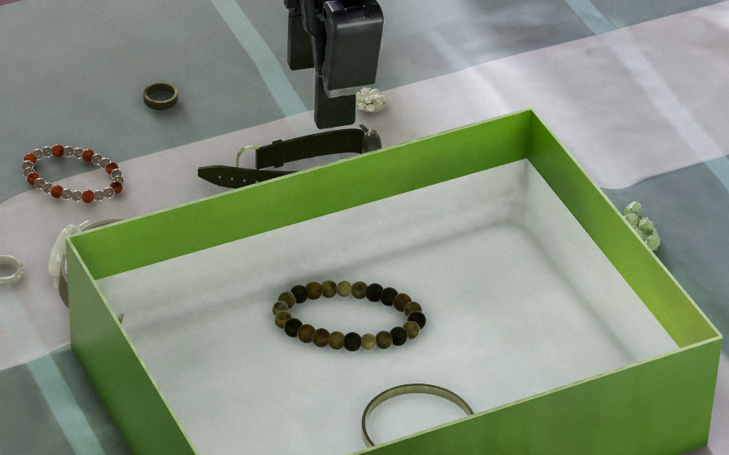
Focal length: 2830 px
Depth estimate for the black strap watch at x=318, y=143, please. 1.62 m
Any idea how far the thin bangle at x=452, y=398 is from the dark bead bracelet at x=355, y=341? 0.06 m
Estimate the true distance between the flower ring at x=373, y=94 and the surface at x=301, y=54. 0.08 m
